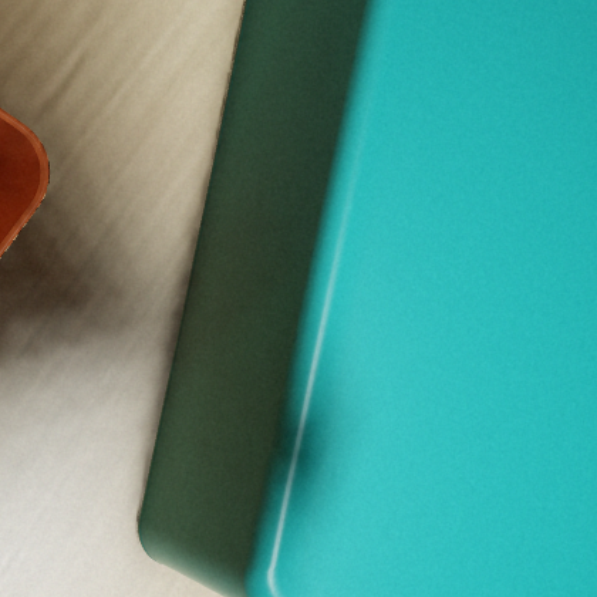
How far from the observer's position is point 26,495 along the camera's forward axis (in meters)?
0.255

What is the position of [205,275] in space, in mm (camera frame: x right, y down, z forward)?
(-27, -7, 259)

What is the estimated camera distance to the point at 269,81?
0.813 ft

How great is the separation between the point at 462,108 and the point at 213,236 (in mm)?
80

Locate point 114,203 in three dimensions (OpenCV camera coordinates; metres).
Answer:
(-0.053, -0.027, 0.258)

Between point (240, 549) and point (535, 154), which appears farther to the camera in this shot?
point (535, 154)

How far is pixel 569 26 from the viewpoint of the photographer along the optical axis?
240 millimetres

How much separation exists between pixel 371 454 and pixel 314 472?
1.6cm

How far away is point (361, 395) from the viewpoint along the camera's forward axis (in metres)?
0.220

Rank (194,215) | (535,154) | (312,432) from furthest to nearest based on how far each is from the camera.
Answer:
(194,215) → (535,154) → (312,432)

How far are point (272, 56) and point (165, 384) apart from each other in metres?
0.101

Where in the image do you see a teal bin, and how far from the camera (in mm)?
[431, 176], 224 mm

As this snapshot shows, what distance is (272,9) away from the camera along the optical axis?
0.254m

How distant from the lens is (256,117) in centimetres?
25.0

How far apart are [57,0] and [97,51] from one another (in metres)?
0.017

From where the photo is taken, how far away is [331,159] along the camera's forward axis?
8.47 inches

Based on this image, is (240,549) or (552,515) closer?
(240,549)

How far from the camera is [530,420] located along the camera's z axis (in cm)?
24.4
